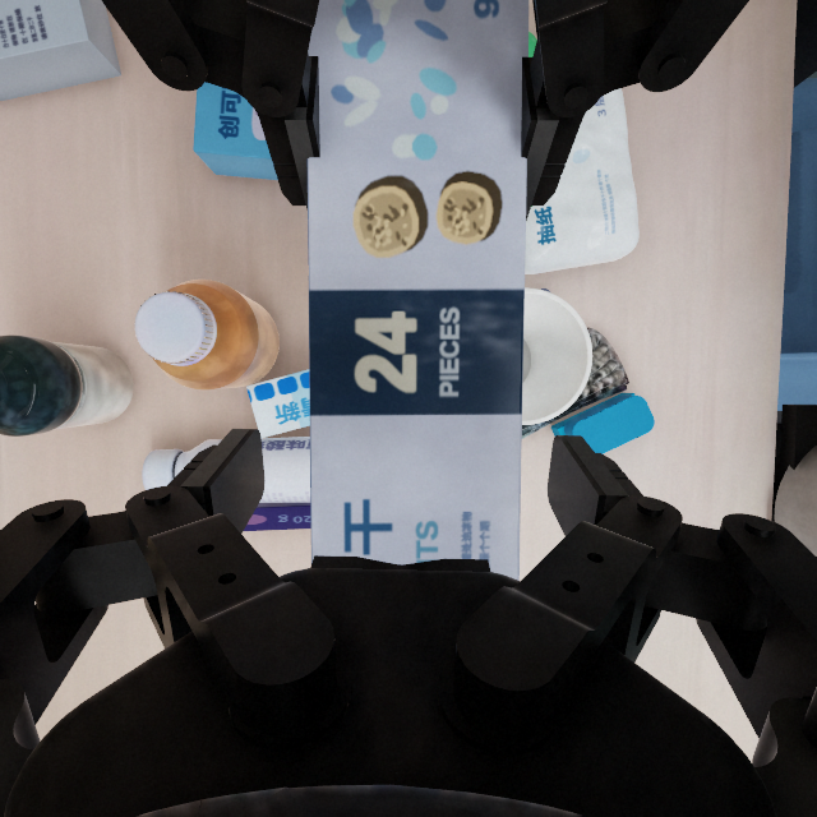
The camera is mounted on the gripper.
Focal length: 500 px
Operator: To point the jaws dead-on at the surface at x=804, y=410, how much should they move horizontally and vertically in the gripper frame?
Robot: 305 millimetres to the right; 68 millimetres down
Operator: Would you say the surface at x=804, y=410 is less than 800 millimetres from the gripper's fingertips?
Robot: Yes
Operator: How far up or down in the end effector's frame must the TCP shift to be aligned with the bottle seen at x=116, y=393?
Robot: 51 millimetres down
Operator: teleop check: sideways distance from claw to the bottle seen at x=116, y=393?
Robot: 218 millimetres to the left
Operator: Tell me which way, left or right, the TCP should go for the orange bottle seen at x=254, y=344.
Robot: Left
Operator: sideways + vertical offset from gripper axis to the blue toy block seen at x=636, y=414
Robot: 162 millimetres to the right; 61 millimetres down
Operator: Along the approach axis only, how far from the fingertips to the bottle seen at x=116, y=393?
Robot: 209 millimetres
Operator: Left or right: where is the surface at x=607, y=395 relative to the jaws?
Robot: Right
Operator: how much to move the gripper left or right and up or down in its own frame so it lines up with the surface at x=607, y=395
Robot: 152 millimetres to the right; 58 millimetres down
